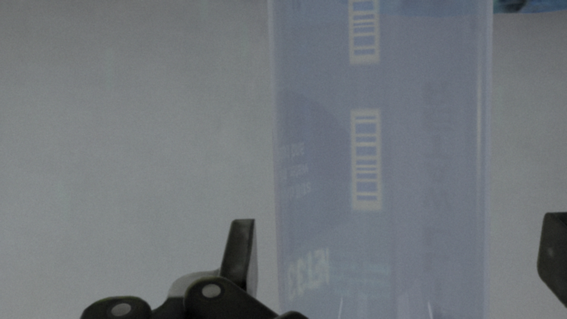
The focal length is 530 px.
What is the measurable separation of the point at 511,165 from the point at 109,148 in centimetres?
70.0

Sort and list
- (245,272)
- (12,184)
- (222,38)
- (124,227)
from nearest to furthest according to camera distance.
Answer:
1. (245,272)
2. (12,184)
3. (124,227)
4. (222,38)

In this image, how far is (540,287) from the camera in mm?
977

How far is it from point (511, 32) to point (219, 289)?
0.934m

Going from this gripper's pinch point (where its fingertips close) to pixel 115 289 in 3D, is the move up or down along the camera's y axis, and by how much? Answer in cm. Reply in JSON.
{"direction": "down", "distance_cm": 12.7}

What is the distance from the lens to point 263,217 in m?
0.771

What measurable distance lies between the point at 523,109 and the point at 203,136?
58.7 centimetres

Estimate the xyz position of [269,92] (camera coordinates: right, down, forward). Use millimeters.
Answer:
(-20, -97, 767)

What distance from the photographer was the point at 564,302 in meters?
0.146

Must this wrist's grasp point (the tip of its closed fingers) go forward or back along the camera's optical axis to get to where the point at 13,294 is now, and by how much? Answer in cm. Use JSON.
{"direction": "forward", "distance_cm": 35.2}

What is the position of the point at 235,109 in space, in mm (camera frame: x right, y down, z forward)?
(-66, -68, 721)

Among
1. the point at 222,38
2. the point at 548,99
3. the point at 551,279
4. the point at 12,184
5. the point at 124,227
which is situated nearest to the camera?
the point at 551,279

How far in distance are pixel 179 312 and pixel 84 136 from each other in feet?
1.620

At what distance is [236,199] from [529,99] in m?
0.561

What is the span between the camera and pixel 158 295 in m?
0.647

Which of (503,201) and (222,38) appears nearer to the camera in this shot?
(222,38)

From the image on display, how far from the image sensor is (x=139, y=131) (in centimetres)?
61.6

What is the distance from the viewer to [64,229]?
0.558 meters

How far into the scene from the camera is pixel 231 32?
709 mm

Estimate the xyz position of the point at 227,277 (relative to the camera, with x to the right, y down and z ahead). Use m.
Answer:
(-0.013, 0.028, 0.124)

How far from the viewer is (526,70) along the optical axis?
3.040 feet

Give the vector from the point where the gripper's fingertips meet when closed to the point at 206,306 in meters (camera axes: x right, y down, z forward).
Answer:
(-0.051, 0.010, -0.064)

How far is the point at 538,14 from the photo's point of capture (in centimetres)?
91.5

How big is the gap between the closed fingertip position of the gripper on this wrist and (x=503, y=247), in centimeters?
88.4

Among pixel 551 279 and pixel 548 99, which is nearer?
pixel 551 279

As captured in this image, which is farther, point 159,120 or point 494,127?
point 494,127

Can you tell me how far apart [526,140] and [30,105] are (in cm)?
79.9
